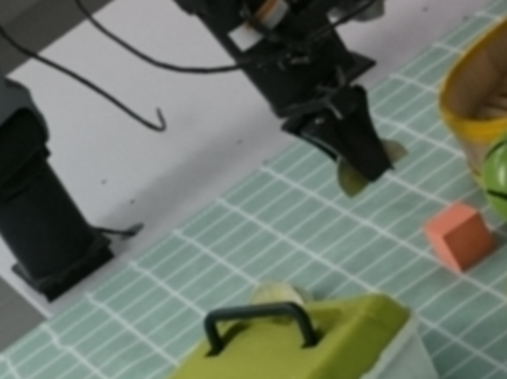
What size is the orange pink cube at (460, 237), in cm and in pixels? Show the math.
Actual size ≈ 4.7 cm
Endpoints: (442, 211), (478, 261)
Size in the image = √((478 − 442)² + (261 − 211)²) = 62 px
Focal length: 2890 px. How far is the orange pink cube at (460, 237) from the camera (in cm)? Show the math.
Depth = focal length × actual size / size in the image = 2890 × 4.7 / 62 = 219.1 cm
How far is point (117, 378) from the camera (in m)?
2.302
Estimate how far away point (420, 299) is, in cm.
212.0
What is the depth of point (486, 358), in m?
1.987
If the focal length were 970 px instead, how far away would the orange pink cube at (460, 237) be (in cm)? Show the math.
Depth = focal length × actual size / size in the image = 970 × 4.7 / 62 = 73.5 cm
